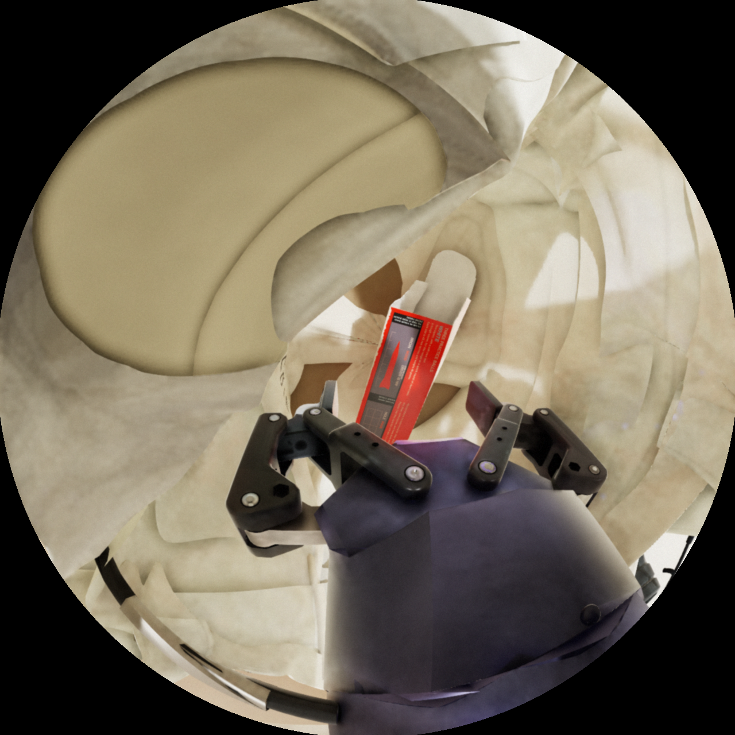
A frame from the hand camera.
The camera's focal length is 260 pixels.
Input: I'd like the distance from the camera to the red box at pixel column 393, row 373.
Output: About 18.0 centimeters.
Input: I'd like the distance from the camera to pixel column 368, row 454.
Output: About 8.0 centimeters.
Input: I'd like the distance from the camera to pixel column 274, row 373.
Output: About 16.0 centimeters.
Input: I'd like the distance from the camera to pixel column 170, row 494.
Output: About 7.1 centimeters.
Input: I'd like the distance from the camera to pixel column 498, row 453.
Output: About 7.9 centimeters.
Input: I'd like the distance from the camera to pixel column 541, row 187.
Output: About 11.4 centimeters.
